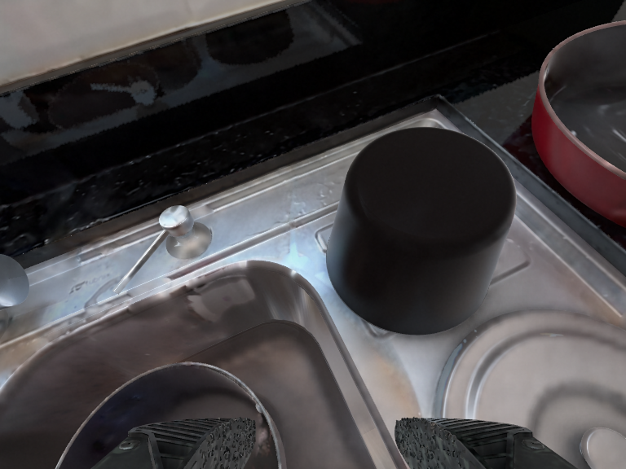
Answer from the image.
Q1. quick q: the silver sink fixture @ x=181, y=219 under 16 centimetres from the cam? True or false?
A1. false

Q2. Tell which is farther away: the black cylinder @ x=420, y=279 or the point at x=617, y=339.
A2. point at x=617, y=339

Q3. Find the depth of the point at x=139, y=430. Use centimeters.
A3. 10

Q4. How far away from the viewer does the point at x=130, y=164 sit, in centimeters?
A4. 35

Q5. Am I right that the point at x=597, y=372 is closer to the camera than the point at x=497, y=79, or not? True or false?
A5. true

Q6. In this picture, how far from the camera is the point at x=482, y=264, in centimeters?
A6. 20

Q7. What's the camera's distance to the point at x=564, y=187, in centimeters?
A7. 28

